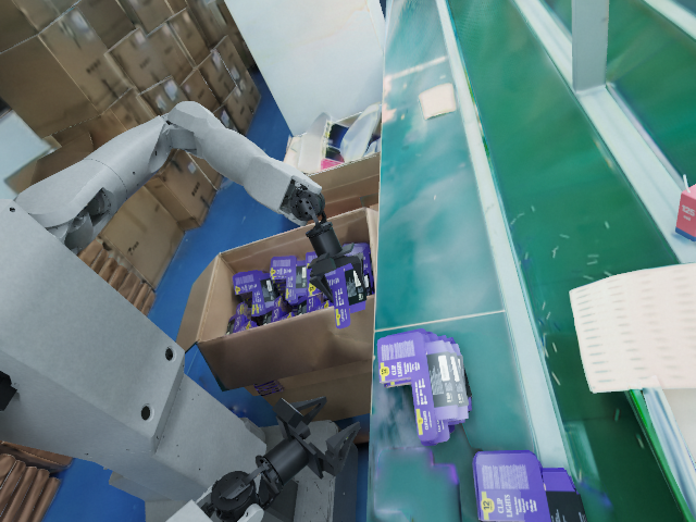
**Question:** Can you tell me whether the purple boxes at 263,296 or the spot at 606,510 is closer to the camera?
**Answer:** The spot at 606,510

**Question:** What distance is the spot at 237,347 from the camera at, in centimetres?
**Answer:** 131 cm

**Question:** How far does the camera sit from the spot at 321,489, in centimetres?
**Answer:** 131 cm

